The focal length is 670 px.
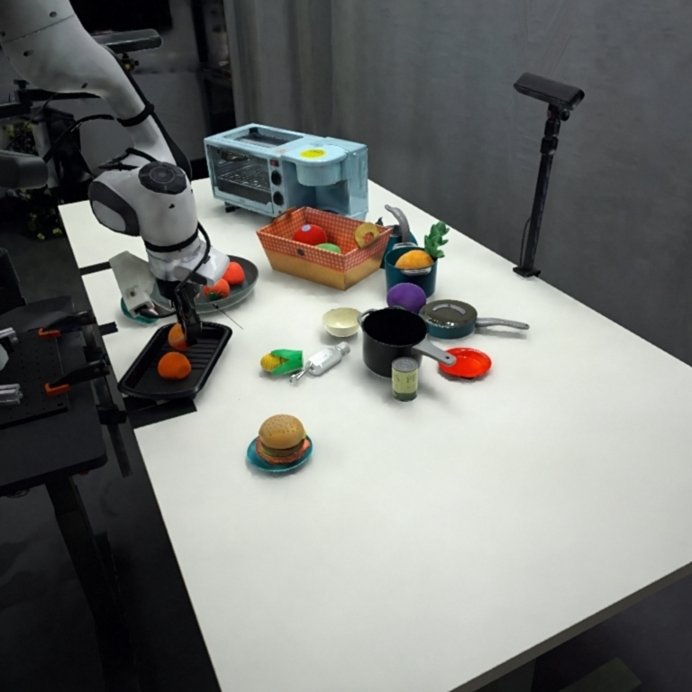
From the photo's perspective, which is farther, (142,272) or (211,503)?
(142,272)

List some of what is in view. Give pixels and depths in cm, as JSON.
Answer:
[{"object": "basket", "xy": [314, 263], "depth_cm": 147.2}, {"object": "orange fruit", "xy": [169, 368], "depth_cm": 118.1}, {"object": "orange toy pineapple", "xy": [432, 241], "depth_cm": 140.2}, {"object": "dark lid", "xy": [452, 311], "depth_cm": 130.6}, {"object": "toy hamburger", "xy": [275, 446], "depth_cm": 97.4}, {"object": "black saucepan", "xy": [399, 341], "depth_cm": 125.1}]

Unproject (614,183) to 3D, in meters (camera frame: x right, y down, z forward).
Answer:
(0.724, -0.439, 1.808)

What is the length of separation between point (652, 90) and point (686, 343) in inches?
25.08

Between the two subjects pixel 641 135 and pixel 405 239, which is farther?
pixel 641 135

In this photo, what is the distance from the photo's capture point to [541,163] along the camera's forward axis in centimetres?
138.0

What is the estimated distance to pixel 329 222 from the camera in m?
1.614

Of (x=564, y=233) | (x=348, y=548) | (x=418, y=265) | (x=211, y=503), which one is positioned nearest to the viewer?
(x=348, y=548)

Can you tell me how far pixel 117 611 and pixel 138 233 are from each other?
3.162 ft

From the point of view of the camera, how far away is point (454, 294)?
1.444 meters

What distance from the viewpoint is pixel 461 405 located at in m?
1.109

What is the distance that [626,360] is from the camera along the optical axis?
1199 mm

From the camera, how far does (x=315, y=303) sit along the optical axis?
143.8cm

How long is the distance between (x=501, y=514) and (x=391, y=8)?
209.2cm

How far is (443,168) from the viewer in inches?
95.58

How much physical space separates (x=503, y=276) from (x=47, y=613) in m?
1.409

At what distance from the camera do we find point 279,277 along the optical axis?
155.1 cm

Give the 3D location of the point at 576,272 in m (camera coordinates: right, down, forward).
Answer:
(0.697, -0.222, 2.028)
